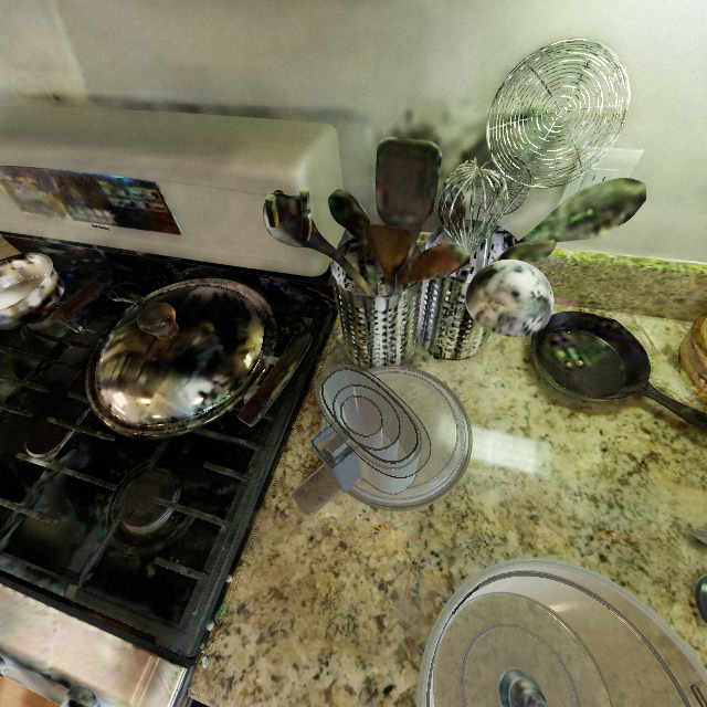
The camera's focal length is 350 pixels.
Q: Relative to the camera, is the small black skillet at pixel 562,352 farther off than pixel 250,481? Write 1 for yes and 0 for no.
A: 1
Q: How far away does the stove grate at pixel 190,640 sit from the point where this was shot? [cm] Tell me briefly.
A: Roughly 37.5 centimetres from the viewpoint.
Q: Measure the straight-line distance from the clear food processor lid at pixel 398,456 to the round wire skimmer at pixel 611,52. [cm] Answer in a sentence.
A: It comes to 45.6 centimetres.
